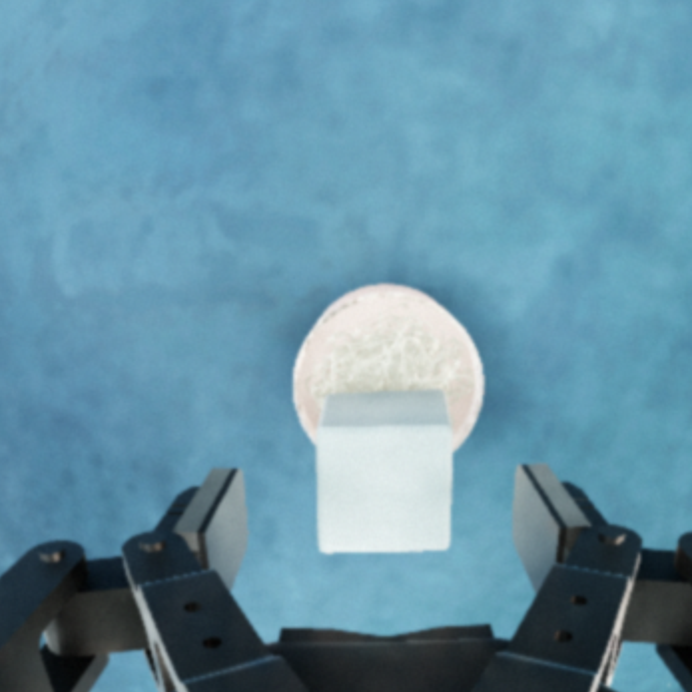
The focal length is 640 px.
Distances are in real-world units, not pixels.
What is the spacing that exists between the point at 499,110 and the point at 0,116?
19.5 cm

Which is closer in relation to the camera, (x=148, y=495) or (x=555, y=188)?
(x=555, y=188)

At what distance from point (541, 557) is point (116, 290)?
7.12 inches

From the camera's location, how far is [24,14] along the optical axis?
0.696ft

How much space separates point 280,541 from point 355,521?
93 mm

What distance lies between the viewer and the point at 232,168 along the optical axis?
22.3 cm

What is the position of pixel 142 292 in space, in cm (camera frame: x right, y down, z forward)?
(-7.7, -2.1, 23.2)

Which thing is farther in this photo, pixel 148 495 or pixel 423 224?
pixel 148 495

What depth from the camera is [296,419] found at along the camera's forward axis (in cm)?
24.0

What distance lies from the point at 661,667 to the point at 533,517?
0.687ft

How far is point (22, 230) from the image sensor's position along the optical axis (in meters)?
0.229

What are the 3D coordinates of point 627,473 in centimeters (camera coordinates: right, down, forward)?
(11.5, 5.2, 24.0)

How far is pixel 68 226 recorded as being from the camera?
0.228m

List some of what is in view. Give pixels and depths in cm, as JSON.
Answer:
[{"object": "pale cube", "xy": [405, 461], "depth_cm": 16.4}, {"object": "round pale pink tin", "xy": [399, 334], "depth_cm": 19.4}]

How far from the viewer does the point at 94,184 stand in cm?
22.5

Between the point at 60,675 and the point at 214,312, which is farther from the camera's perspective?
the point at 214,312

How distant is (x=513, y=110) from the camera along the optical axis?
0.215m

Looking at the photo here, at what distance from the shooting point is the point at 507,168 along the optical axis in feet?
0.719
